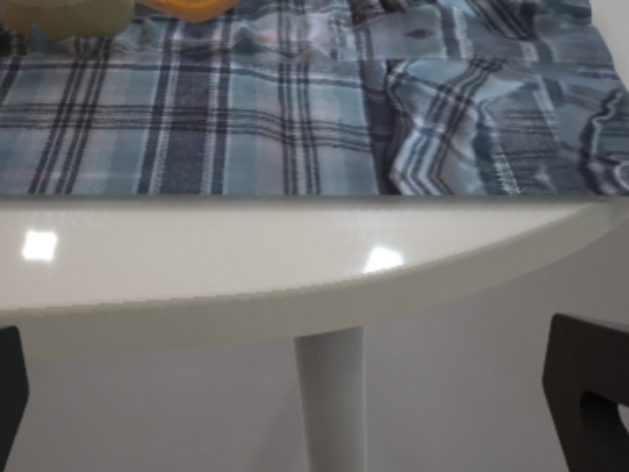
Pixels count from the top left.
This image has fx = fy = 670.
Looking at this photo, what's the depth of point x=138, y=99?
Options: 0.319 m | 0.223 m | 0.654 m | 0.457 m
0.319 m
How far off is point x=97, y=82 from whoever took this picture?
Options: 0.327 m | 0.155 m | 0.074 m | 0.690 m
0.327 m
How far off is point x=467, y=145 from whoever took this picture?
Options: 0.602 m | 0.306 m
0.306 m
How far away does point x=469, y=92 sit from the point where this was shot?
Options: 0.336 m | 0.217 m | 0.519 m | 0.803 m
0.336 m
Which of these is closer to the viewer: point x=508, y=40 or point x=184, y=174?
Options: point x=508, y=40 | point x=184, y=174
point x=184, y=174
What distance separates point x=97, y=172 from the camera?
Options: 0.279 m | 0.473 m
0.279 m
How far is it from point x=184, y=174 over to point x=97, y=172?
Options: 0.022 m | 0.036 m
0.036 m
